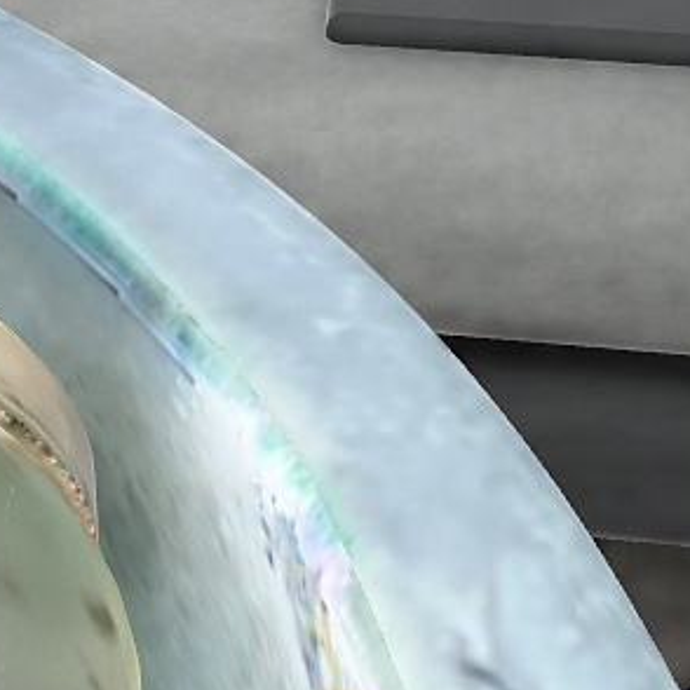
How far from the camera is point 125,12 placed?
1.221ft

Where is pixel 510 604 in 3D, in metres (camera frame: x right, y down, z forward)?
(0.017, 0.027, 0.138)

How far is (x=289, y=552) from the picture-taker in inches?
6.04

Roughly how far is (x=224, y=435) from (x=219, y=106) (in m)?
0.203

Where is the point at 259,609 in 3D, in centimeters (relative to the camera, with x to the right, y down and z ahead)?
(-1.1, 3.4, 16.9)

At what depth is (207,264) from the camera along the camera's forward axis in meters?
0.178

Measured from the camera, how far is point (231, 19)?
0.373 m

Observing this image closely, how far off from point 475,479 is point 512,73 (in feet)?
0.758

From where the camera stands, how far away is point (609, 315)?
377 mm

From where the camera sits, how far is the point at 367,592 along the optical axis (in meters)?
0.140

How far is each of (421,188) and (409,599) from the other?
229 millimetres

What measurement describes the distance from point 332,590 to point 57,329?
0.267ft

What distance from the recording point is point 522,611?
0.450ft

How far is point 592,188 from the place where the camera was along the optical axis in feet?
1.167

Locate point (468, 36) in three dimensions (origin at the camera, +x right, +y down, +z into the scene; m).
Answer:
(0.033, -0.083, 0.365)

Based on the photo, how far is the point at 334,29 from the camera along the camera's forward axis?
36.4cm

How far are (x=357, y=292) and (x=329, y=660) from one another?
52 mm

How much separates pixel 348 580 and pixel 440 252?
229 mm
